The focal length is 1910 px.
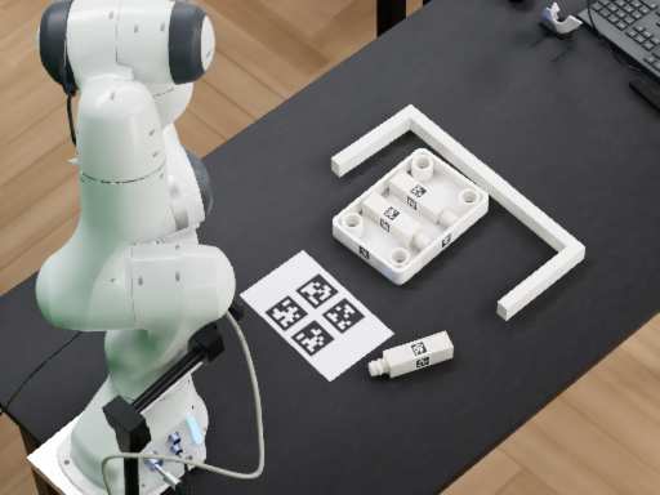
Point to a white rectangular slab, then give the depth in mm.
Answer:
(377, 254), 2918 mm

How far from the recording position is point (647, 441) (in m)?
3.595

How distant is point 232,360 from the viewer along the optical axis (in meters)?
2.847

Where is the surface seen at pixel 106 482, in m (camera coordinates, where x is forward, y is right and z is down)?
(2.471, -0.289, 0.304)

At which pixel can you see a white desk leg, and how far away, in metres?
(419, 355), 2.808 metres

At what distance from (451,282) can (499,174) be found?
227 millimetres

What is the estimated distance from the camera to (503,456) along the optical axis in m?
3.582

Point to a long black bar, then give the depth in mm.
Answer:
(652, 98), 3114 mm

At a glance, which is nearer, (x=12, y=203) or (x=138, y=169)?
(x=138, y=169)

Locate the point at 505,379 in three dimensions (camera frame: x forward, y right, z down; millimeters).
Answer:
(2815, 259, 194)

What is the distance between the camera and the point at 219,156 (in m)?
3.082

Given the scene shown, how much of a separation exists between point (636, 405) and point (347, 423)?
3.383ft

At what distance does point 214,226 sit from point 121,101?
0.715 meters

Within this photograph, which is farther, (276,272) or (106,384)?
(276,272)

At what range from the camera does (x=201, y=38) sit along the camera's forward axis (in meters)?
2.337

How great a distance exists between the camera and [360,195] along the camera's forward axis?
9.933ft

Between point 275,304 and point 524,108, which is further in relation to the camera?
point 524,108

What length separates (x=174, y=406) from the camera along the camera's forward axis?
2643 mm

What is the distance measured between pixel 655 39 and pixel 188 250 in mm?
1080

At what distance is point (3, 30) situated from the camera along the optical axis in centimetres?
426.9
